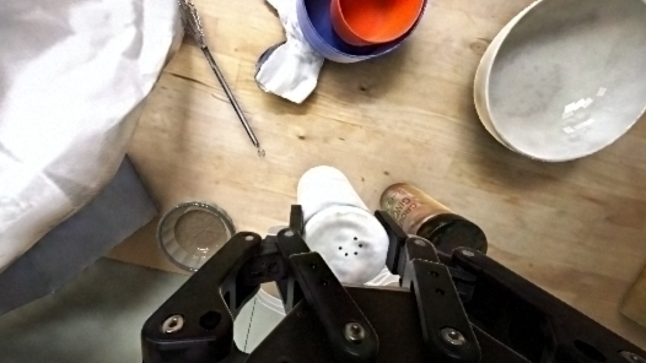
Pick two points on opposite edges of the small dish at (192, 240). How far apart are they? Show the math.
Actual span ≈ 8.4 cm
Edge pixels: (165, 256), (218, 206)
Apparent span = sqrt((218 - 165)^2 + (256 - 206)^2) = 73 px
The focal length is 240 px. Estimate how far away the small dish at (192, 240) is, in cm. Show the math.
Distance = focal length * actual span / apparent span = 240 * 8.4 / 73 = 27.6 cm
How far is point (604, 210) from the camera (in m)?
0.280
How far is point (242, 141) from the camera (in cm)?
27.0
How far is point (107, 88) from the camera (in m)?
0.181
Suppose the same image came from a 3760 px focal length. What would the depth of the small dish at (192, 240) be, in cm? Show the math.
Distance = focal length * actual span / apparent span = 3760 * 8.4 / 73 = 432.7 cm
